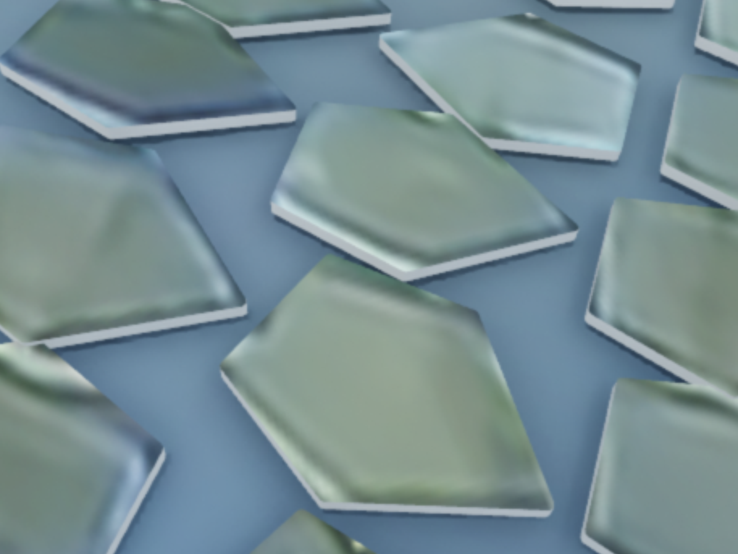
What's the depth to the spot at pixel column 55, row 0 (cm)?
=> 20.9 cm
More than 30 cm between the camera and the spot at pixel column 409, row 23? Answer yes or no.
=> no
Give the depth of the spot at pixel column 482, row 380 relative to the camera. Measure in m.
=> 0.160 m
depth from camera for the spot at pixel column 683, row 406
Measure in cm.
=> 16.2 cm
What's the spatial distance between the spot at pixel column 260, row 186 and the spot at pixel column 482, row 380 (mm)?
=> 58 mm
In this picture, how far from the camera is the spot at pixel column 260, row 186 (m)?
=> 0.183 m
